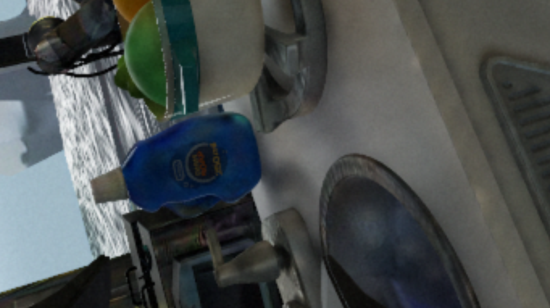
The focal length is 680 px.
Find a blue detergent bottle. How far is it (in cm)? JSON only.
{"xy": [204, 149], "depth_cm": 50.1}
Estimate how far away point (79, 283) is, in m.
0.166
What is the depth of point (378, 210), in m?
0.423
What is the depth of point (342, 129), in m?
0.373
